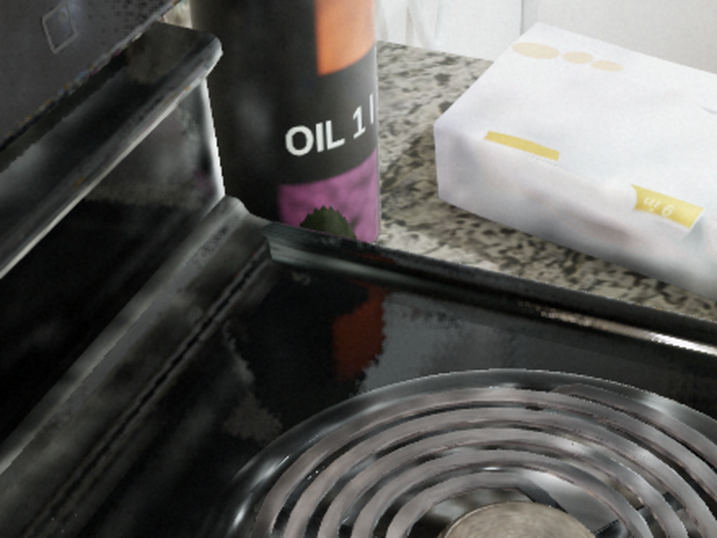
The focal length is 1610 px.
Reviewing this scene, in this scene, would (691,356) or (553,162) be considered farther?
(553,162)

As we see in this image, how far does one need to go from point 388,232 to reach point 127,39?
28.8 cm

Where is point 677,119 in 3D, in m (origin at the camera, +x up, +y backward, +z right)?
(0.075, -0.816, 0.161)

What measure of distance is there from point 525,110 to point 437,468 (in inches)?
11.49

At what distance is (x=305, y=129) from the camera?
739mm

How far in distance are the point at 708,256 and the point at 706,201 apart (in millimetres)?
26

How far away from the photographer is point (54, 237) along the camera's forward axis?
2.034 ft

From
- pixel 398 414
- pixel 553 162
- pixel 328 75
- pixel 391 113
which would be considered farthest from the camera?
pixel 391 113

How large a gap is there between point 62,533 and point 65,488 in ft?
0.063

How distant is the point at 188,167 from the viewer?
2.323 ft

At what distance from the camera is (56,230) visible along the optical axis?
24.42 inches

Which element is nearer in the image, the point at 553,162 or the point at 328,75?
the point at 328,75

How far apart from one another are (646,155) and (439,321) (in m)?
0.169

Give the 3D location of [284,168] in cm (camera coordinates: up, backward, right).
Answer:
(4.6, -75.0, -3.4)

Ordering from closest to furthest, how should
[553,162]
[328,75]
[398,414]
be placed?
1. [398,414]
2. [328,75]
3. [553,162]

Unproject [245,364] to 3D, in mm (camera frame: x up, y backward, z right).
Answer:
(-39, -668, -47)

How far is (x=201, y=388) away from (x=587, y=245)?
0.801 feet

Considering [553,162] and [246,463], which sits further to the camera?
[553,162]

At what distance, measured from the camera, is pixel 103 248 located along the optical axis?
654mm

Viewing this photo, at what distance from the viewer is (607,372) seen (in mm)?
655

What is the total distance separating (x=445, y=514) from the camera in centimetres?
63.9

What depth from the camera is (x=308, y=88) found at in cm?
72.7

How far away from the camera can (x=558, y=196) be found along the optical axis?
31.56 inches
